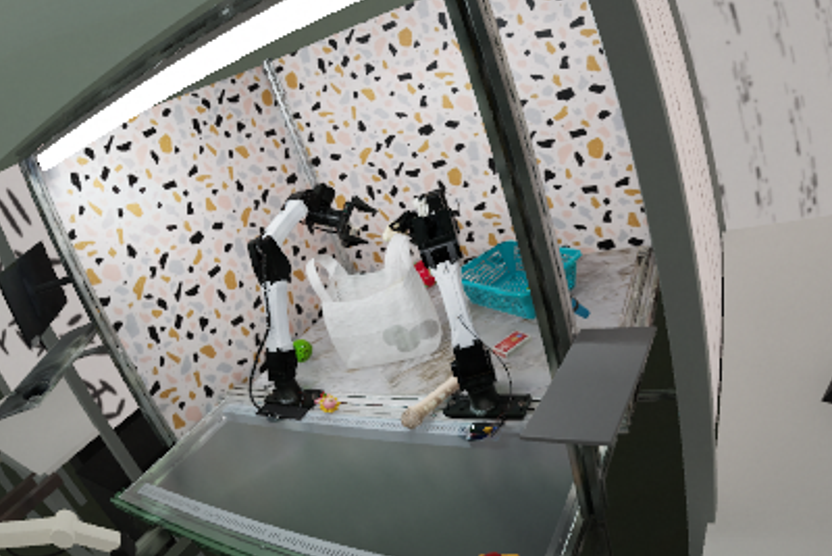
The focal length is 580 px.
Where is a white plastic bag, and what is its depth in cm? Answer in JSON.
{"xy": [375, 317], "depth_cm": 153.3}
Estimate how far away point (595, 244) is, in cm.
180.5
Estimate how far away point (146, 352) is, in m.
1.572
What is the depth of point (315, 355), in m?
1.822
